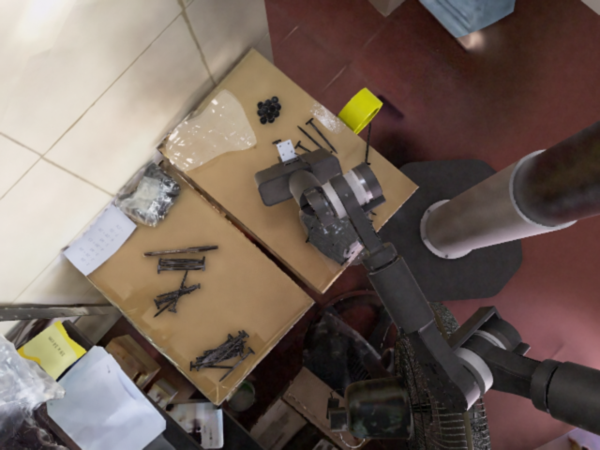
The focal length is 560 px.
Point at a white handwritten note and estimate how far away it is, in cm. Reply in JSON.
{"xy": [97, 238], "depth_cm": 114.0}
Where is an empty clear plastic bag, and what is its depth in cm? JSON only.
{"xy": [206, 132], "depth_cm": 109.8}
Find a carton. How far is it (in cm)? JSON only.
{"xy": [240, 272], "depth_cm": 114.2}
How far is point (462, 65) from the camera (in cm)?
212.1
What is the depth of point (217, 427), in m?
1.54
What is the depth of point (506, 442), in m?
1.96
